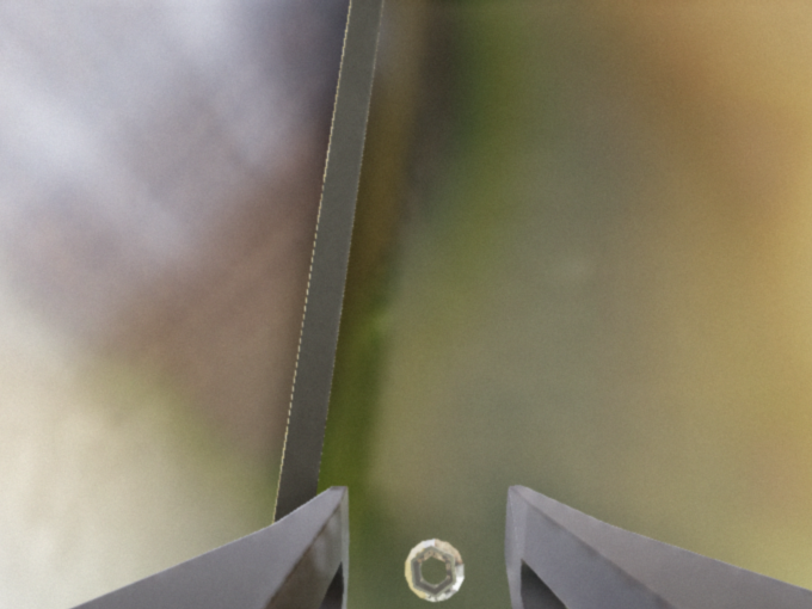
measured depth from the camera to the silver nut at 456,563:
13.0 cm.
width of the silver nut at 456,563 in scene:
1.1 cm.
